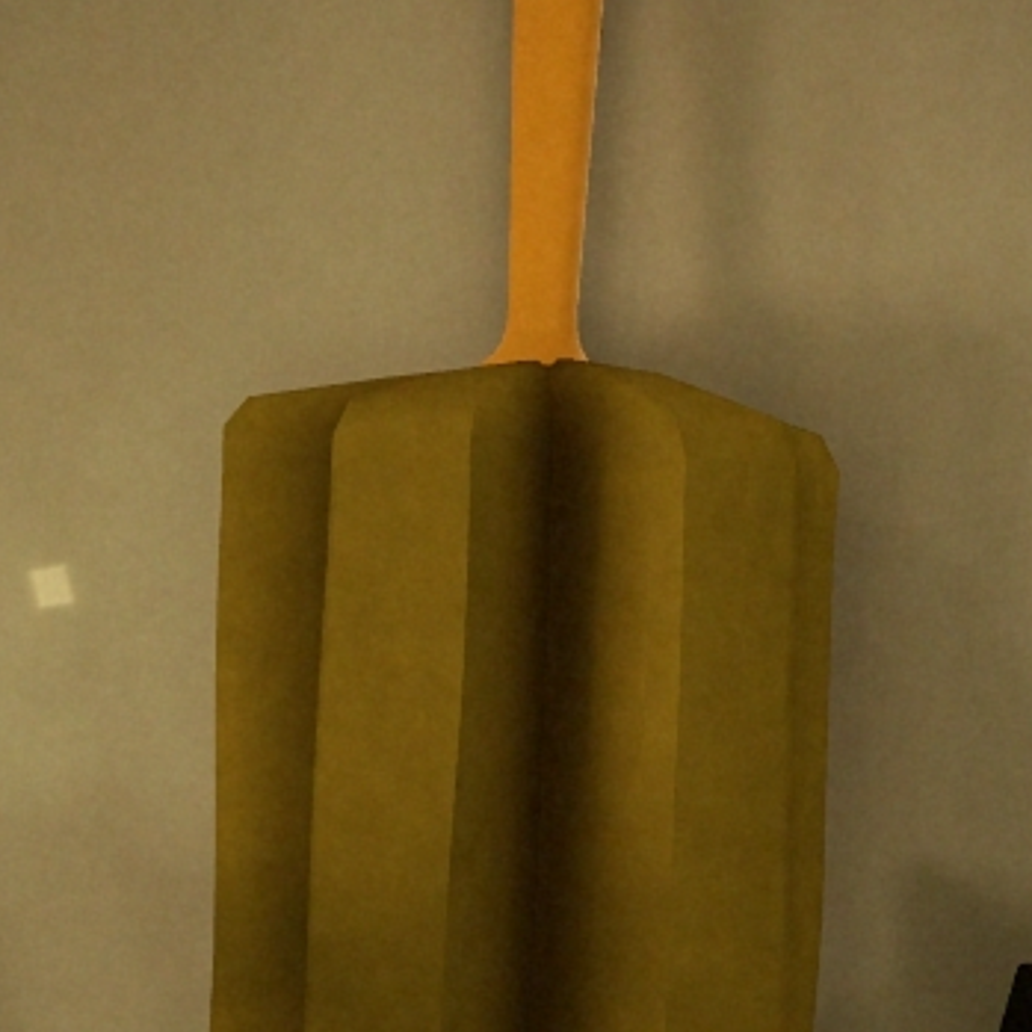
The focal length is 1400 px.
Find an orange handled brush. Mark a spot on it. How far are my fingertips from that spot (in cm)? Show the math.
Where the fingertips would meet: pixel (482, 1015), depth ≈ 12.1 cm
Orange handled brush: pixel (533, 584), depth ≈ 11.0 cm
Forward = object depth - fingertip depth = 11.0 - 12.1 = -1.1 cm
Right of the fingertips ≈ 0.4 cm
Down from the fingertips ≈ -3.7 cm
Total distance = √(forward² + right² + down²) = √((-1.1)² + 0.4² + (-3.7)²) = 3.9 cm
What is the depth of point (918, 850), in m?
0.147
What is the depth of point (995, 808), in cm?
14.3
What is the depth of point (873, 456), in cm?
14.1
